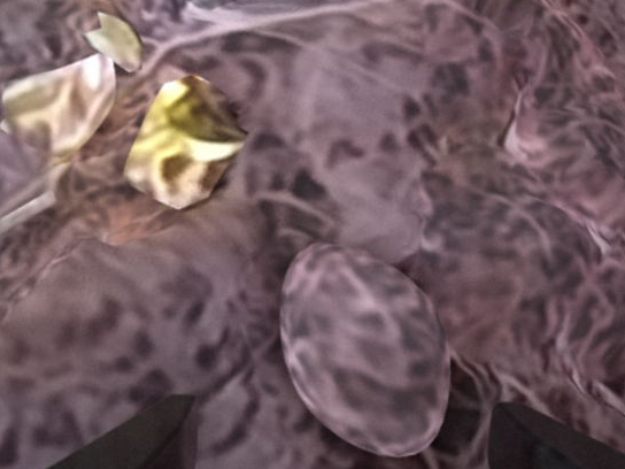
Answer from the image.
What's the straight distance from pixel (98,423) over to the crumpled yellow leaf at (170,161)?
6.8 centimeters
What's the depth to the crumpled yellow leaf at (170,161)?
17.5 centimeters
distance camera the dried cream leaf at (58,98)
20.1 centimeters
